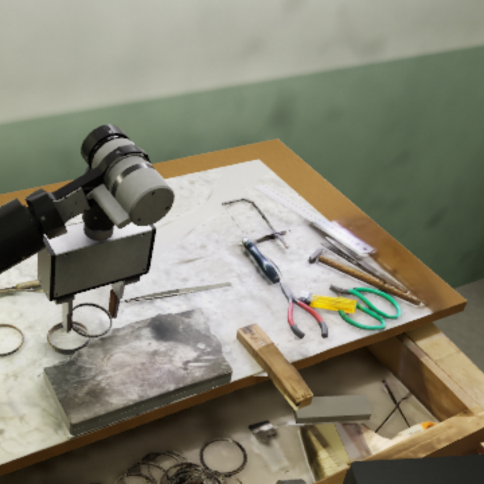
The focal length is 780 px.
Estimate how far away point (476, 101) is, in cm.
204.9
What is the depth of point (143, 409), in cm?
104.1
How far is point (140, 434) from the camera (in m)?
1.19
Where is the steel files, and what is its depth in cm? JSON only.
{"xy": [373, 269], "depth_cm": 133.3}
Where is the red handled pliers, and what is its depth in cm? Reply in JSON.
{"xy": [293, 299], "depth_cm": 124.9}
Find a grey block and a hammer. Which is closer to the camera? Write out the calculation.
Grey block: pixel (160, 352), depth ≈ 110.5 cm
Hammer: pixel (365, 278), depth ≈ 130.3 cm
Compare the depths: 110.5 < 130.3
Closer to the camera: grey block
